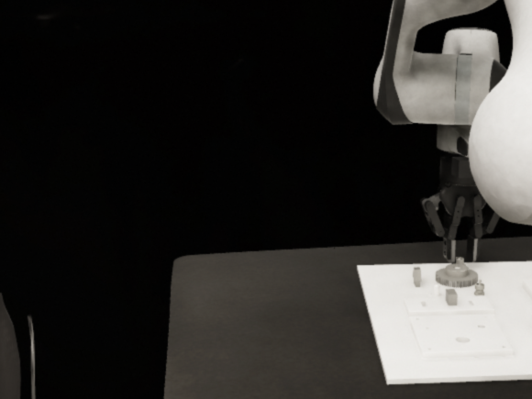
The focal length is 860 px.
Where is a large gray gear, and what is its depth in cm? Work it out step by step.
Position in the image: (464, 272)
Edges: (435, 276), (477, 276)
Size in the image = 477 − 435 = 42 px
True size ≈ 6.2 cm
Distance from the camera = focal length × true size ÷ size in the image = 860 × 6.2 ÷ 42 = 127.0 cm
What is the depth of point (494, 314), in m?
1.148
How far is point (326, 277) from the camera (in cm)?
130.5
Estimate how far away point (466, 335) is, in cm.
106.3
